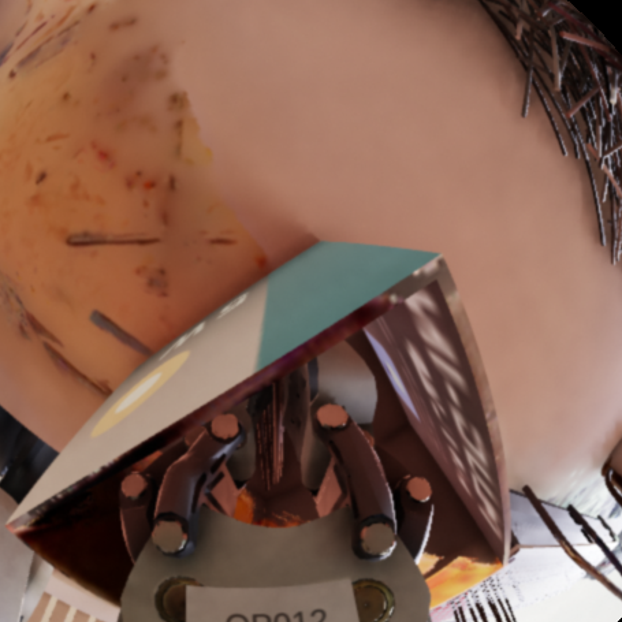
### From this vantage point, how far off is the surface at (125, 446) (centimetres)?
Approximately 4.2 centimeters.

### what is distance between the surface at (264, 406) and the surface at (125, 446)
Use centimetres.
About 7.2 centimeters.

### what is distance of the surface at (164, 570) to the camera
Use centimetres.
Its depth is about 4.3 centimeters.

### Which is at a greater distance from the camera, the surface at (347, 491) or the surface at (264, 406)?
It would be the surface at (264, 406).

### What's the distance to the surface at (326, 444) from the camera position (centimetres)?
The camera is 7.2 centimeters from the surface at (326, 444).

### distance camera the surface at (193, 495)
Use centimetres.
5.6 centimeters from the camera.

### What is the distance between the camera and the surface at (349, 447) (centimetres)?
About 6.7 centimeters.

